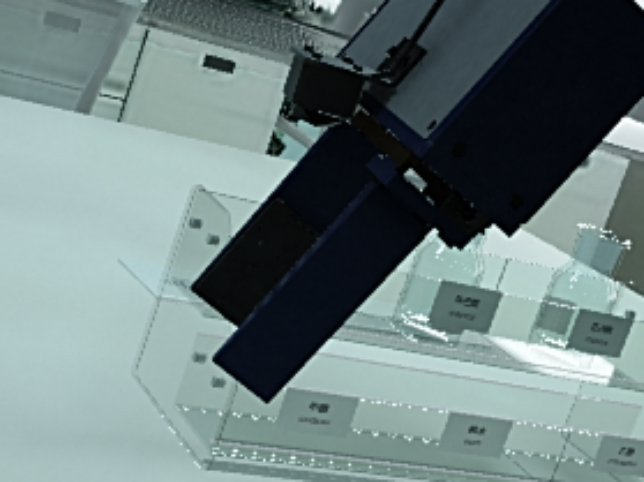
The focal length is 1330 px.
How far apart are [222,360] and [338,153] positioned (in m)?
0.109

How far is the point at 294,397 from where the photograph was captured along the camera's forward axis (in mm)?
702

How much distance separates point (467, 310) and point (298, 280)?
357mm

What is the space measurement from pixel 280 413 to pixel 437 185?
0.274m

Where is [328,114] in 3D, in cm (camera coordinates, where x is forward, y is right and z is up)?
(47.9, 0.2, 4.6)

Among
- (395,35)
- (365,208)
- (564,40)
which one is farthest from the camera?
(395,35)

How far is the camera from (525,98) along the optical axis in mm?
422

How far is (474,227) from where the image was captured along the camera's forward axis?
0.434m

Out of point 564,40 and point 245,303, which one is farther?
point 245,303

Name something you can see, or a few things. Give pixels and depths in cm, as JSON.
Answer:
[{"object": "clear acrylic reagent rack", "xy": [548, 432], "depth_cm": 79.2}]

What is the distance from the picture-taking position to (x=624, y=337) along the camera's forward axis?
0.872m

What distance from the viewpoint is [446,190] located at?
1.474ft

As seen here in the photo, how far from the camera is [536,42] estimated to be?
0.418 metres

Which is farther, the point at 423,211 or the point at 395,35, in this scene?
the point at 395,35

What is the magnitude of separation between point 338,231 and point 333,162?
8.0cm

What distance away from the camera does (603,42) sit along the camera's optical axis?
0.422m

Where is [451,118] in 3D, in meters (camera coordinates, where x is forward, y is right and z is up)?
(0.421, 0.041, 0.039)

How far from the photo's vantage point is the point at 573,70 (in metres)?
0.423
